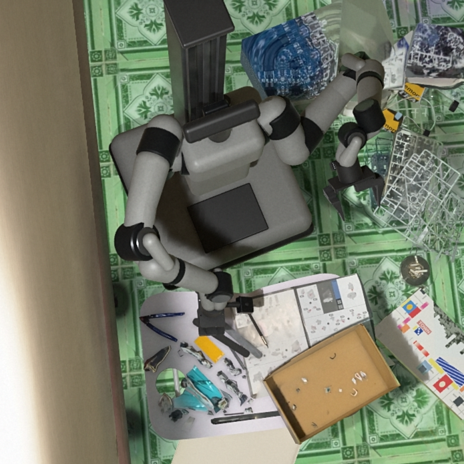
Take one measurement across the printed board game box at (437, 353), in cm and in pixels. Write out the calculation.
Actual size ≈ 19.9 cm
Edges: (415, 376), (461, 330)
Size in pixels = √((461 − 415)² + (376 − 330)²) = 65 px
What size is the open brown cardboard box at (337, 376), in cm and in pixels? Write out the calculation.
Actual size ≈ 31.5 cm
Edges: (278, 412), (379, 352)
Size in pixels = √((379 − 278)² + (412 − 352)²) = 117 px
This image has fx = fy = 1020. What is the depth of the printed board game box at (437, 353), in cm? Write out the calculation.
Distance = focal length × actual size ÷ size in pixels = 1020 × 19.9 ÷ 65 = 312.3 cm
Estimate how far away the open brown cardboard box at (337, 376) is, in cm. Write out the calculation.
Distance = focal length × actual size ÷ size in pixels = 1020 × 31.5 ÷ 117 = 274.6 cm
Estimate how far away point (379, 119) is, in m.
2.330
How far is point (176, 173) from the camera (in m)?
2.984
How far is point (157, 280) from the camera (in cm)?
229.7
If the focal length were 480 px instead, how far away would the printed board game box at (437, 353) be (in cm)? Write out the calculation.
Distance = focal length × actual size ÷ size in pixels = 480 × 19.9 ÷ 65 = 147.0 cm
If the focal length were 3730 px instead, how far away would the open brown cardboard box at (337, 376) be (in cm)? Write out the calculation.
Distance = focal length × actual size ÷ size in pixels = 3730 × 31.5 ÷ 117 = 1004.2 cm
